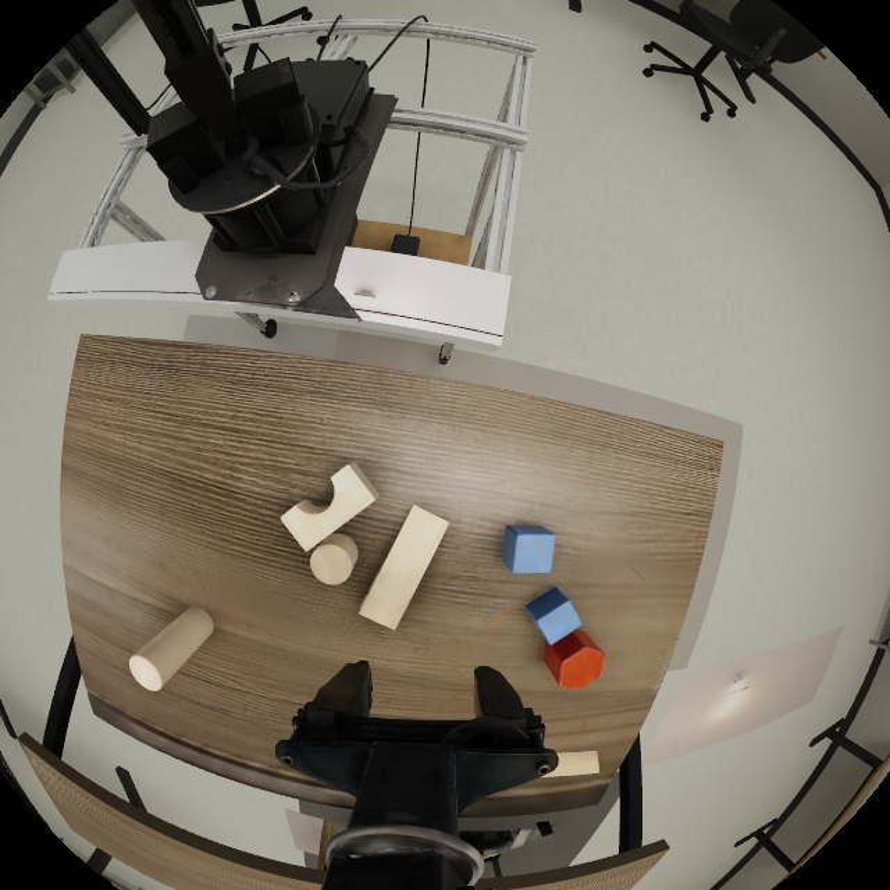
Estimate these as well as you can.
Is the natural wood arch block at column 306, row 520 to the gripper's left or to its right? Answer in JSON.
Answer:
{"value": "left"}
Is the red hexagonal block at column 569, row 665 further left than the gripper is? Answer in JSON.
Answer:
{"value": false}
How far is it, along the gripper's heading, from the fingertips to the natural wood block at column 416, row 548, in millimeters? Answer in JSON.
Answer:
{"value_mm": 94}
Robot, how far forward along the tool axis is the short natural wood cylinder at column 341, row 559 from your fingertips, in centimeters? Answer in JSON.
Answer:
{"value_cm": 6.8}
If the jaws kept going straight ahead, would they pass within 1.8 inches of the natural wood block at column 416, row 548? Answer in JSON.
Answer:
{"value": false}
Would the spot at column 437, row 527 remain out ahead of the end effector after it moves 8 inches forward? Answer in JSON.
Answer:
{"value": false}
